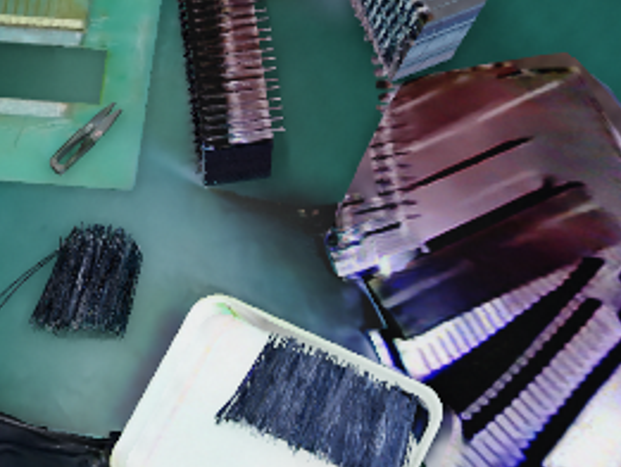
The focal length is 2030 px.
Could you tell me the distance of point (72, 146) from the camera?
219.2 cm

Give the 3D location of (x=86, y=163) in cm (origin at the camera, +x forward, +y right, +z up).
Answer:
(218.9, -24.1, 7.6)

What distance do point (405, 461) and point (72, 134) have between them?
0.51 m

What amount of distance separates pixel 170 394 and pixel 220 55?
1.181 feet

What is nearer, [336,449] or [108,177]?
[336,449]

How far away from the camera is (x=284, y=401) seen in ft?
6.77

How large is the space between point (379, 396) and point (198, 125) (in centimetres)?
34.9

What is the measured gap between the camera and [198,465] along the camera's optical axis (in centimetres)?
205.1

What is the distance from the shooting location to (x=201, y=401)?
207.8cm

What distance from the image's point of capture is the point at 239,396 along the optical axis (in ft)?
6.80

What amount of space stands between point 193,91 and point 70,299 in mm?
257

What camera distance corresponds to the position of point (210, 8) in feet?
7.12

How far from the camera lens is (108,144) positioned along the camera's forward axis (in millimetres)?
2198

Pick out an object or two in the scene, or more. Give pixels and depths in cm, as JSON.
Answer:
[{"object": "green fixture board", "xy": [67, 10], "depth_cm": 226.1}]

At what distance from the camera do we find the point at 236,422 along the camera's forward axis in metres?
2.06

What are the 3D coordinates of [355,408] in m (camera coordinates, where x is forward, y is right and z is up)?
(2.063, 0.046, -0.177)
